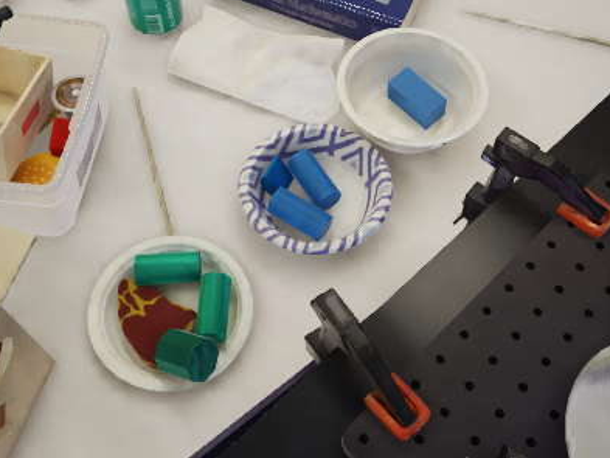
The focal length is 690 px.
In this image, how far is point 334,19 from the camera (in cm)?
80.2

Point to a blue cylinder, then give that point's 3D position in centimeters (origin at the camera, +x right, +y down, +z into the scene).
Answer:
[317,179], at (1.2, -4.9, 68.9)

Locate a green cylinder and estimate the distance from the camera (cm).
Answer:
(213, 308), 62.2 cm

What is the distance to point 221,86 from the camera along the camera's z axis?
30.23 inches

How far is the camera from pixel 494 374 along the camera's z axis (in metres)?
0.470

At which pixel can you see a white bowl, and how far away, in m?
[471,97], 0.733 m

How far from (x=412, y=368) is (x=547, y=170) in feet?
0.586

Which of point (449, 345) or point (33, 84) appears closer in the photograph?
point (449, 345)

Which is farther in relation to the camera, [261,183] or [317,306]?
[261,183]

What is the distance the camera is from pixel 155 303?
641mm

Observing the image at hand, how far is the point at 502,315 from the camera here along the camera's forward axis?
0.490 meters

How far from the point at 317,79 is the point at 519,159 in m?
0.310

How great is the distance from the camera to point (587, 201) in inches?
20.33

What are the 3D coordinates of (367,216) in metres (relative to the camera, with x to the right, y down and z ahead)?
(0.061, -0.012, 0.680)

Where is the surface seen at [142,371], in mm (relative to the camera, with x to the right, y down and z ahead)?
(-145, 127, 612)

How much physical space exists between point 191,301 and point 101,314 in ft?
0.272

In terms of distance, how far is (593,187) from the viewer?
54.3 centimetres

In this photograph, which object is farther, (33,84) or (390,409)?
(33,84)

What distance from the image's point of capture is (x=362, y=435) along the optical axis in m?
0.448

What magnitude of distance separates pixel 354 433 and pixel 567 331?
0.167 meters

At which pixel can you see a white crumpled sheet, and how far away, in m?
(232, 61), 0.780 m
